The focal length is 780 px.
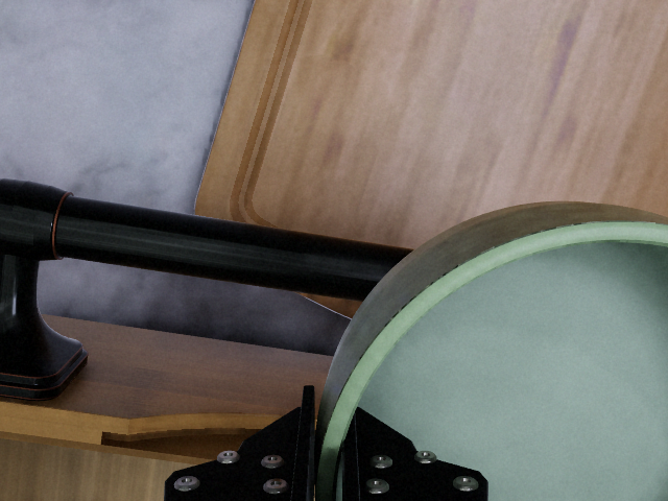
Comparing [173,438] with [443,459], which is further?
[173,438]

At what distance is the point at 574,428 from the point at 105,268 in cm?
23.2

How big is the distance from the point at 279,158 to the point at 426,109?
2.65 inches

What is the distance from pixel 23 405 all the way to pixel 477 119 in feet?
0.702

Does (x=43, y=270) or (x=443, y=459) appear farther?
(x=43, y=270)

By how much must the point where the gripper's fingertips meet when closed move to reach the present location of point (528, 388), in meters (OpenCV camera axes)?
(0.052, -0.007, 0.019)

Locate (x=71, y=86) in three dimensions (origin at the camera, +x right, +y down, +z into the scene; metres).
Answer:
(-0.116, -0.072, 0.345)

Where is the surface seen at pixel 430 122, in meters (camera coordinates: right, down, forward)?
(0.042, -0.056, 0.341)

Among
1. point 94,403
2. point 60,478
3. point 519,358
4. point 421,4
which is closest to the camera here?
point 519,358

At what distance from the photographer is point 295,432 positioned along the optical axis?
0.540 feet

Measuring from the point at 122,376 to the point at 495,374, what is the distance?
14.9cm

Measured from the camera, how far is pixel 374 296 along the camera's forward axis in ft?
0.560

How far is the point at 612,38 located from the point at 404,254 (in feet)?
0.491

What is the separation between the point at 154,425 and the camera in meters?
0.260

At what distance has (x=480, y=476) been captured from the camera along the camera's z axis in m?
0.146

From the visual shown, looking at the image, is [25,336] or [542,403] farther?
[25,336]

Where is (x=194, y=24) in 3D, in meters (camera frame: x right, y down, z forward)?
(-0.061, -0.099, 0.342)

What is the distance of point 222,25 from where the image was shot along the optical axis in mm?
343

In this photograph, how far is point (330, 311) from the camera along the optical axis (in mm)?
367

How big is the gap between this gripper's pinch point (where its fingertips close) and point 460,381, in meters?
0.040

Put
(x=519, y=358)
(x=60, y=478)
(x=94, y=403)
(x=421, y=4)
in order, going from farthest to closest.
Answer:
1. (x=60, y=478)
2. (x=421, y=4)
3. (x=94, y=403)
4. (x=519, y=358)

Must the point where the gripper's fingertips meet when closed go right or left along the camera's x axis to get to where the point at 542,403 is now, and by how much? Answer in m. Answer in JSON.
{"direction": "right", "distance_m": 0.055}

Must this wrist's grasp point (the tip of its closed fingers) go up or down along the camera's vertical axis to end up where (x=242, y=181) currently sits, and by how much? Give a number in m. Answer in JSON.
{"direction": "up", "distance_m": 0.073}

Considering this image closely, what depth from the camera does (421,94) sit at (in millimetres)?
338

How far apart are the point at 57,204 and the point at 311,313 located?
142mm

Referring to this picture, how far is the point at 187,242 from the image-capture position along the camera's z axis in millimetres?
260

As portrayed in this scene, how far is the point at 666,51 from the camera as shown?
1.111 ft
